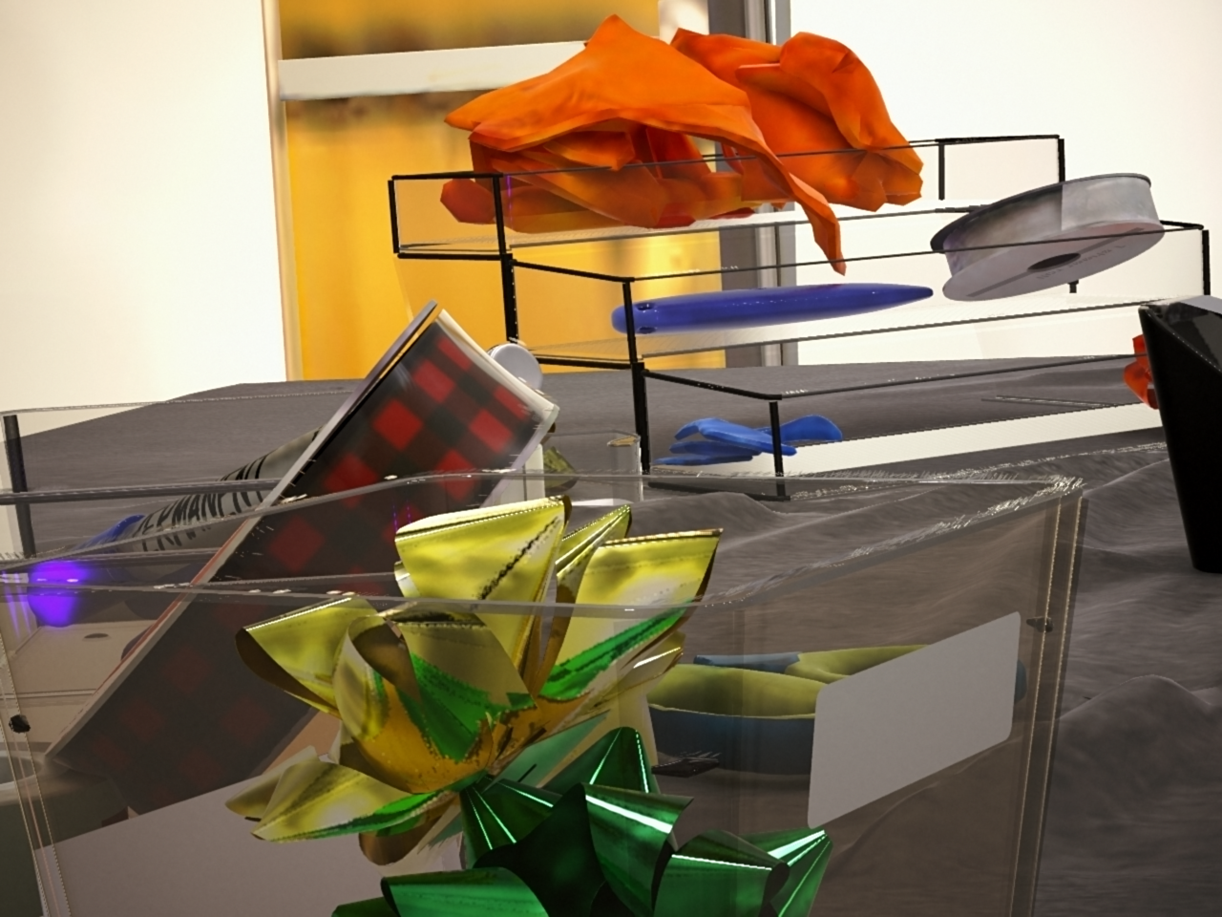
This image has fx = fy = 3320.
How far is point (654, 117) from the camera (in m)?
1.14
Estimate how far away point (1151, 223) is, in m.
1.17
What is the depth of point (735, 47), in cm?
121.3
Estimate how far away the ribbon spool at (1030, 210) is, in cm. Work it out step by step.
Real size ≈ 6.9 cm
Edges: (960, 217), (1153, 200)
Size in pixels = √((1153 − 960)² + (217 − 200)²) = 194 px
Depth = focal length × real size ÷ size in pixels = 3320 × 6.9 ÷ 194 = 118.1 cm
